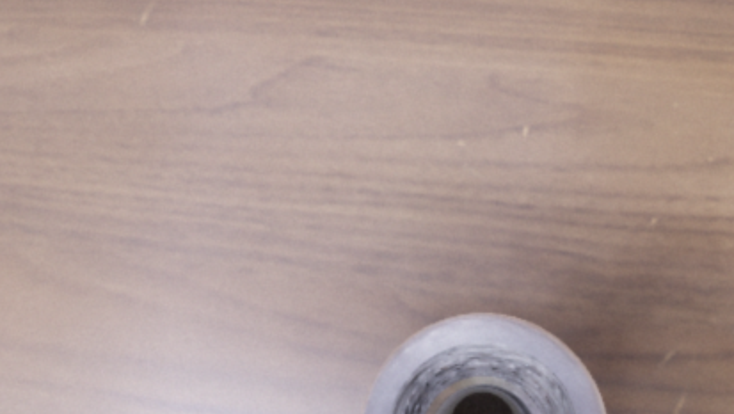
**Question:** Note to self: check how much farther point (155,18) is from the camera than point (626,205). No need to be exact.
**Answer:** 4cm

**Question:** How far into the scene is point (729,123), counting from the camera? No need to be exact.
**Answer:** 25cm

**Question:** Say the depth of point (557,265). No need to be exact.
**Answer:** 24cm

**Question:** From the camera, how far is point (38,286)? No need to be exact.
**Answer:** 27cm

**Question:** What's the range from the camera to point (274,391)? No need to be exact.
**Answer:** 25cm

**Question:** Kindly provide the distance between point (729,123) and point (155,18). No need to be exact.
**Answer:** 21cm

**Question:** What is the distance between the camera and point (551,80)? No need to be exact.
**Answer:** 26cm

